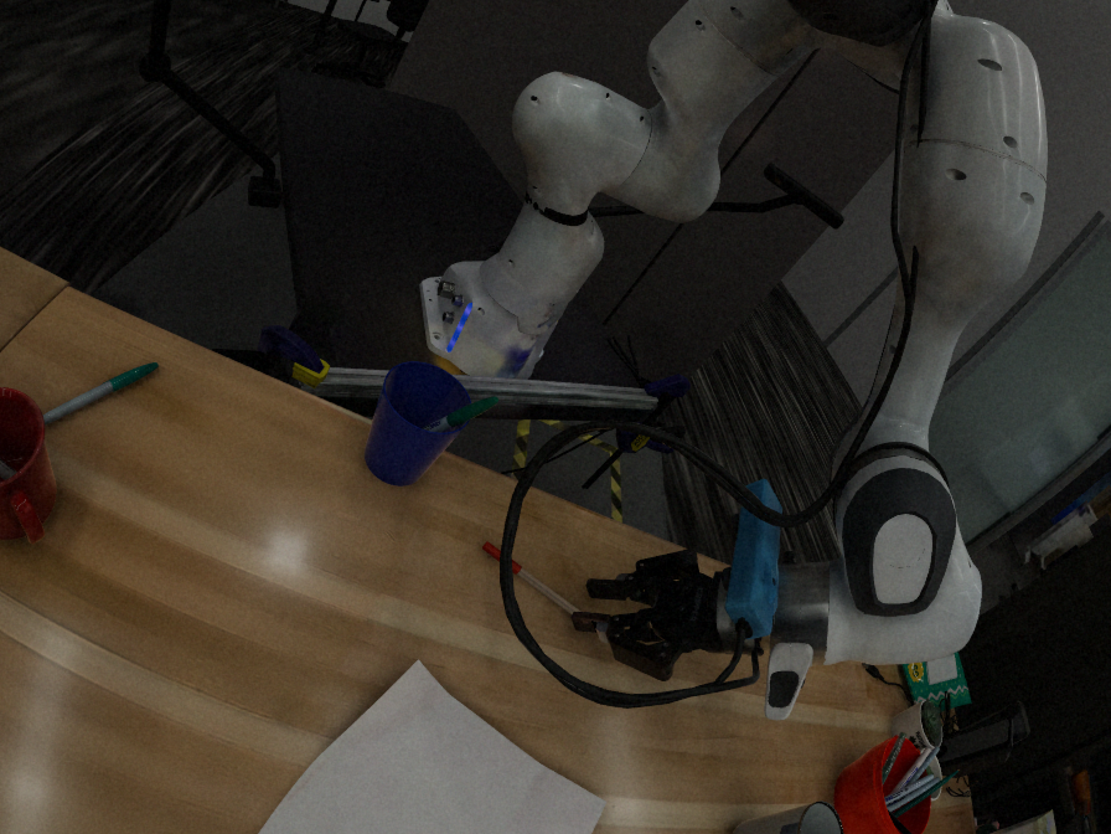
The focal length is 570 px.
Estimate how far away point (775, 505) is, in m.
0.416
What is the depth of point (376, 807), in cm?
33.3
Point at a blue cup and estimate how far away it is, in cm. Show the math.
Pixel: (430, 400)
Endpoints: (401, 486), (436, 366)
Span in the image = √((436 - 401)² + (486 - 366)²) = 125 px
True span ≈ 11.5 cm
Distance from the camera = focal length · true span / span in the image = 570 · 11.5 / 125 = 52.4 cm
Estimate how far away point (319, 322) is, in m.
0.673
